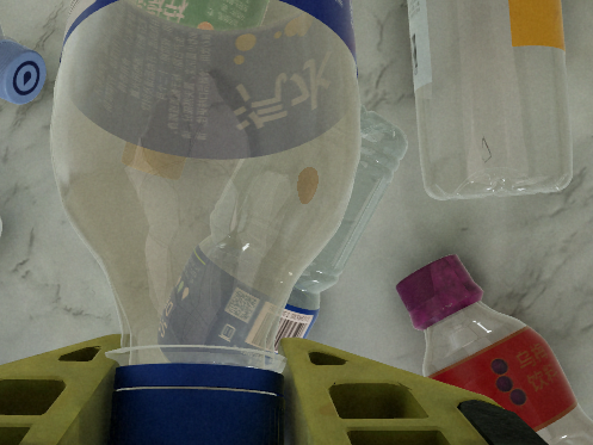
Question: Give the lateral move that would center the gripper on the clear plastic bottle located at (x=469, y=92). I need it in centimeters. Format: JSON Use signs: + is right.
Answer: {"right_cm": 9.1}

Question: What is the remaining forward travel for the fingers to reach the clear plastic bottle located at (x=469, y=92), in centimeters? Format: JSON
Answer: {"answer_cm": 13.3}

